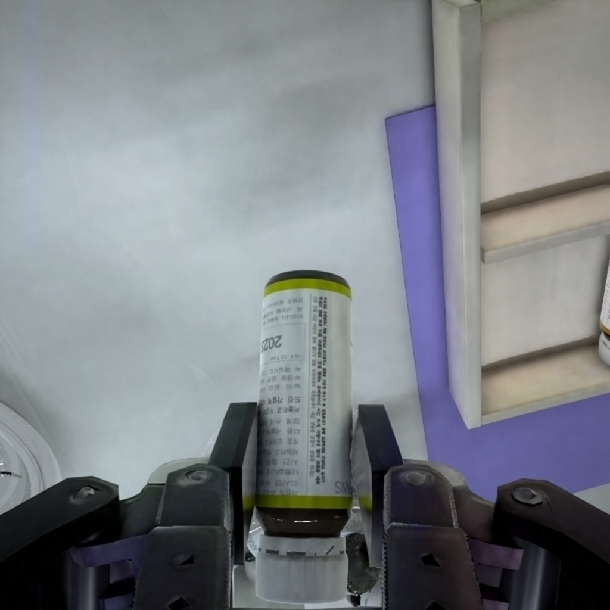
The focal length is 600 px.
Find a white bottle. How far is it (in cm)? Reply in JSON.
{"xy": [320, 467], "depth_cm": 13.7}
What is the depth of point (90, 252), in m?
0.225
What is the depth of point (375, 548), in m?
0.120
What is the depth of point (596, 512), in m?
0.097
